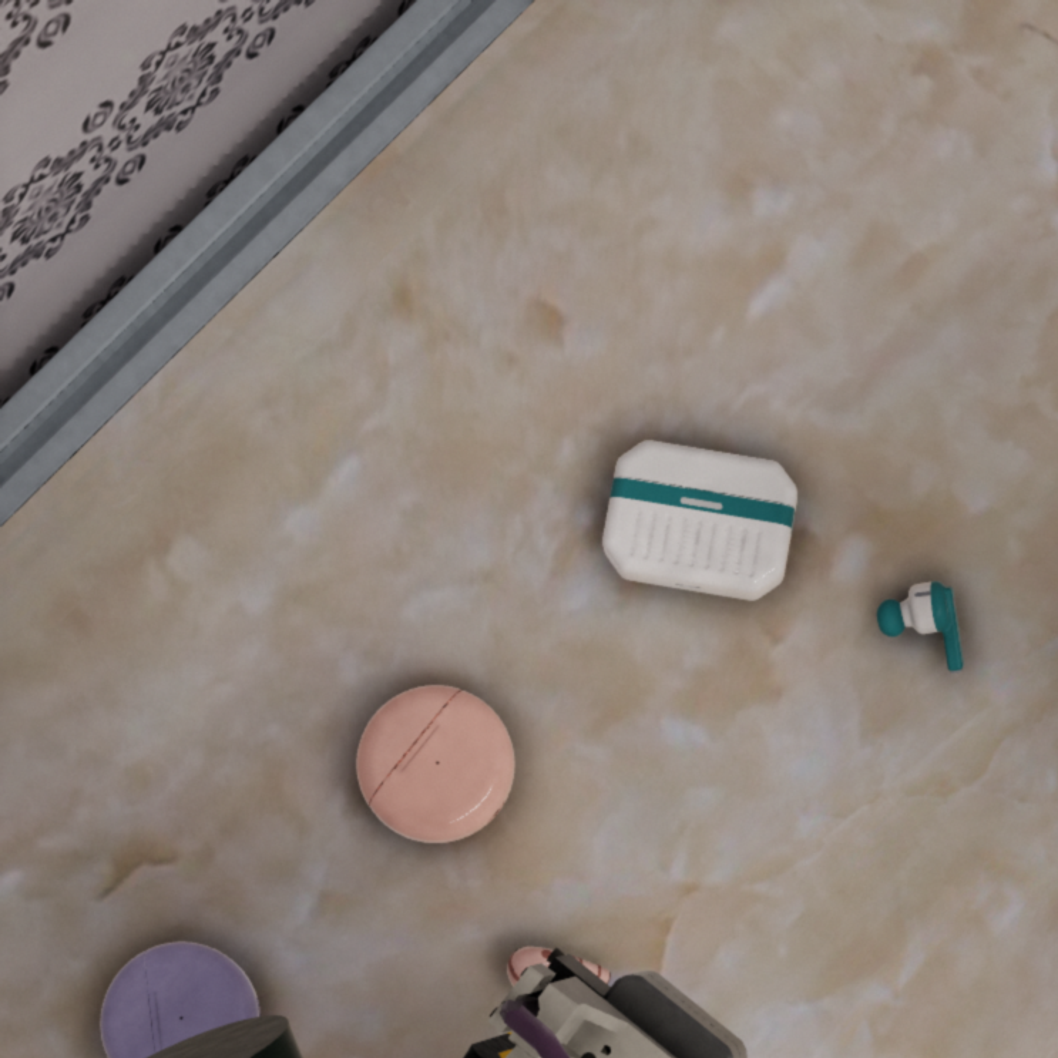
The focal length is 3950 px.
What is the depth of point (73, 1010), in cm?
128.4
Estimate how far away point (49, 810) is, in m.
1.297
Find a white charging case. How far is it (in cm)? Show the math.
Location: (752, 501)
Opposite edges: (609, 505), (791, 535)
Size in pixels = √((791 - 609)² + (535 - 505)²) = 184 px
Real size ≈ 6.0 cm
Distance from the camera = focal length × real size / size in pixels = 3950 × 6.0 / 184 = 128.8 cm
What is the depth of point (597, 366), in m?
1.325
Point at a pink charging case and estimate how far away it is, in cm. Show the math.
Location: (432, 734)
Opposite edges: (380, 708), (491, 820)
Size in pixels = √((491 - 380)² + (820 - 708)²) = 158 px
Real size ≈ 5.1 cm
Distance from the camera = focal length × real size / size in pixels = 3950 × 5.1 / 158 = 127.5 cm
